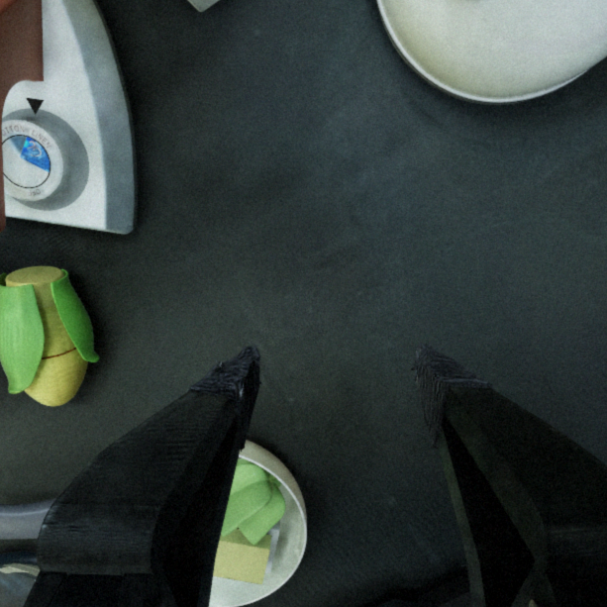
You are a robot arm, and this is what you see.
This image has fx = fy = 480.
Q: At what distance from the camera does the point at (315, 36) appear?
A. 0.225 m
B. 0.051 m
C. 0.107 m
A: A. 0.225 m
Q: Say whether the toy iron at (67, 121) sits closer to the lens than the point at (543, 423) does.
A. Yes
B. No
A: B. No
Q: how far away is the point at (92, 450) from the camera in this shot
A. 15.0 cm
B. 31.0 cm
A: B. 31.0 cm
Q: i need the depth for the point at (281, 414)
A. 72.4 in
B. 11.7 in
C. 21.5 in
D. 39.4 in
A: B. 11.7 in
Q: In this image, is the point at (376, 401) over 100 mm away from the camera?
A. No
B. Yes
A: B. Yes
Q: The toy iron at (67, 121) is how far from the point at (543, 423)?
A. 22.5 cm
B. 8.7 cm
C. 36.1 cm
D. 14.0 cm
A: A. 22.5 cm
